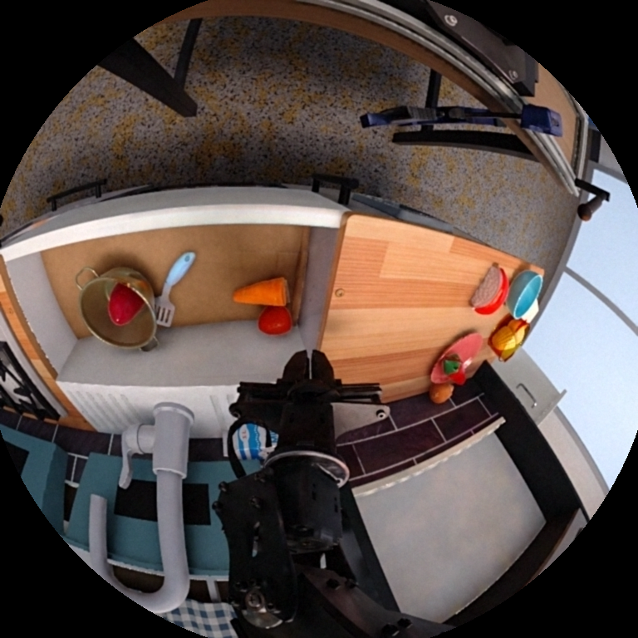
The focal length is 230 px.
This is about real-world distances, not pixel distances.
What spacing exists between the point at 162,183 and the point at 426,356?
718 millimetres

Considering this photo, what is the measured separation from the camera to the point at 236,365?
23.0 cm

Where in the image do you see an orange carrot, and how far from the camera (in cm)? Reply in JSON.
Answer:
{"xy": [276, 287], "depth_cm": 23.7}

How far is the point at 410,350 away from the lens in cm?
25.3

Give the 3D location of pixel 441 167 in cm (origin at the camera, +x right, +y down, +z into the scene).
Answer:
(43.2, -53.4, 61.9)

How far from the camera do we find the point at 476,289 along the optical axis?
8.74 inches

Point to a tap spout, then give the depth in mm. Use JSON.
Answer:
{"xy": [169, 485], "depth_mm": 141}

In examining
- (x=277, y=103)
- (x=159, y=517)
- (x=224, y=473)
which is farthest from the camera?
(x=277, y=103)

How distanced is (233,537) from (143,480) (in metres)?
0.217

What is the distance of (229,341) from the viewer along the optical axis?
0.842 ft

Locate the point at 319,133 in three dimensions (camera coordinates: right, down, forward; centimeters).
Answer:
(0.1, -50.4, 49.2)

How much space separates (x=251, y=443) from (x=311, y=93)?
0.764 metres

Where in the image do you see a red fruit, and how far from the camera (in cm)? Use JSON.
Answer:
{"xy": [278, 316], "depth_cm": 25.5}

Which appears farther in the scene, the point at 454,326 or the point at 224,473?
the point at 454,326

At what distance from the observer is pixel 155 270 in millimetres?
198

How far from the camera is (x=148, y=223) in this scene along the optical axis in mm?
114

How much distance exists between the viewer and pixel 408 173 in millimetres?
616

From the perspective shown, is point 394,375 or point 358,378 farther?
point 394,375

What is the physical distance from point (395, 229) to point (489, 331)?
264 millimetres

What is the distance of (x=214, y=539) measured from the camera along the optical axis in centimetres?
13.0

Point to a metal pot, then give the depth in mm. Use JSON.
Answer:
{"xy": [96, 311], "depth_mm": 174}
